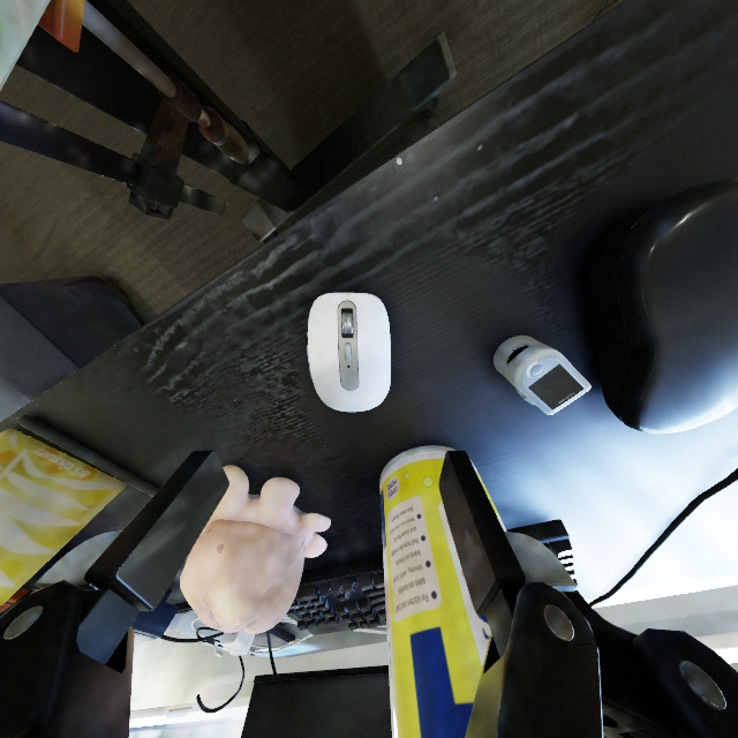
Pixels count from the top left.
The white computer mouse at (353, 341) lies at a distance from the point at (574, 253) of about 15.9 cm.
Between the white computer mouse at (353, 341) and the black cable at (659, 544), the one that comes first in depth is the white computer mouse.
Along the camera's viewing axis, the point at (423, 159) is 12.5 cm out.
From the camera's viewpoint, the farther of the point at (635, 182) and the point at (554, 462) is the point at (554, 462).
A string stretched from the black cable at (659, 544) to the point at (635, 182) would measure 47.6 cm.
